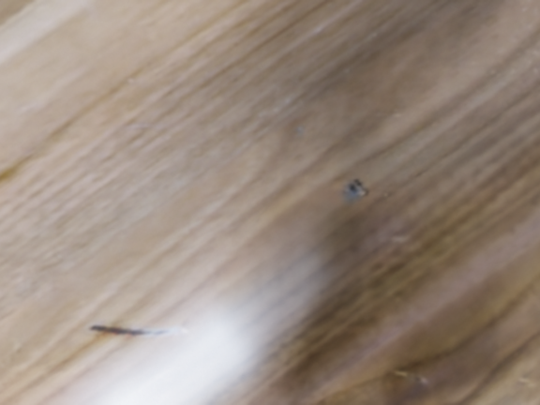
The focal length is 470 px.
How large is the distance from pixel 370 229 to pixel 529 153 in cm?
6.9

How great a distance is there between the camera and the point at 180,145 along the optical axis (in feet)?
0.599

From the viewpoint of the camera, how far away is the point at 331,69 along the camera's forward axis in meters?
0.183

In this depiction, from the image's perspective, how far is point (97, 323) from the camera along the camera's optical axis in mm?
182

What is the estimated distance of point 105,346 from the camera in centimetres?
18.2

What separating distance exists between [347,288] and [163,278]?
71 mm

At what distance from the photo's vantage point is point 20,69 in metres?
0.183

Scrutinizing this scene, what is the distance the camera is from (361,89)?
0.183 m

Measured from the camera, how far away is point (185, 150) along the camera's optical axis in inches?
7.19

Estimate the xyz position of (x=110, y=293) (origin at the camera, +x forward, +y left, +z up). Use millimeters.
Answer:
(182, 61, -35)

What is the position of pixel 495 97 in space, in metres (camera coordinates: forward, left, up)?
(0.182, -0.088, 0.041)

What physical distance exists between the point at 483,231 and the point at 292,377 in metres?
0.093

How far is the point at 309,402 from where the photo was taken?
0.596ft

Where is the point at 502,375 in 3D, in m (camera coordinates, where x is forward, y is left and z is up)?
(0.181, -0.090, -0.067)

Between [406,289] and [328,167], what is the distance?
0.056m

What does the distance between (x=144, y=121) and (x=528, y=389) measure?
0.595ft

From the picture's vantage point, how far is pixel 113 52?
18.3cm

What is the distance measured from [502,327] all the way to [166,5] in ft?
0.592
